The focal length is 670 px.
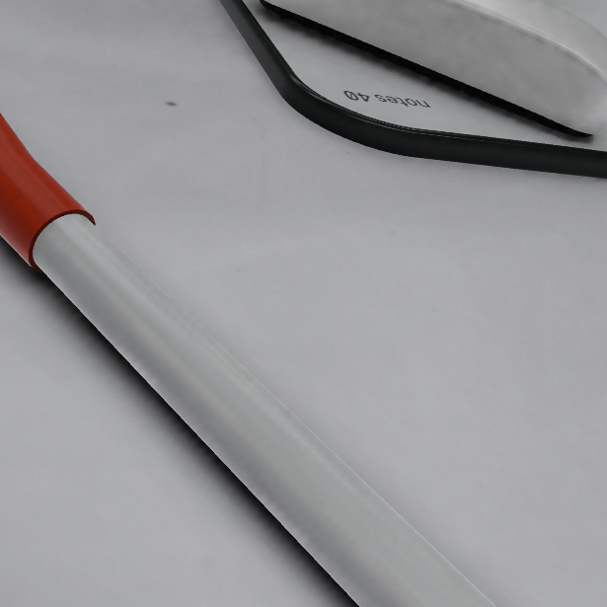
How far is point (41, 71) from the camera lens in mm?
156

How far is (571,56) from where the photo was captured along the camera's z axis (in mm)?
192

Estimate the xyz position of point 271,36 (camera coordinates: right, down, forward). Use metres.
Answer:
(-0.010, -0.085, 0.210)

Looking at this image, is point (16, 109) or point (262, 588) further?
point (16, 109)

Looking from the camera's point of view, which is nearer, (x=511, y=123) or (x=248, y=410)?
(x=248, y=410)

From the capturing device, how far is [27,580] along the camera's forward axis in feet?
0.220

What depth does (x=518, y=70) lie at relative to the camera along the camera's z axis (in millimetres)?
199

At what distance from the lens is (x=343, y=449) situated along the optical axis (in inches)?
3.70

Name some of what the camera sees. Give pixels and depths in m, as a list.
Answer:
- red capped white marker (199,386): 0.080 m
- white whiteboard eraser (588,80): 0.194 m

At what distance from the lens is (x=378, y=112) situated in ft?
0.600

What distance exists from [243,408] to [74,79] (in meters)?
0.114

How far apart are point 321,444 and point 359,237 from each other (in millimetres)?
69

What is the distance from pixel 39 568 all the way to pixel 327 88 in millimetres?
151

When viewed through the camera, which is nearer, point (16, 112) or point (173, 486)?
point (173, 486)

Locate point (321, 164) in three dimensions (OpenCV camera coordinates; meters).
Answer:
(0.004, -0.034, 0.161)

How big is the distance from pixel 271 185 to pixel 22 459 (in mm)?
86

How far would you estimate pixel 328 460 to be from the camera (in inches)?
3.02

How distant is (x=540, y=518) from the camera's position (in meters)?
0.096
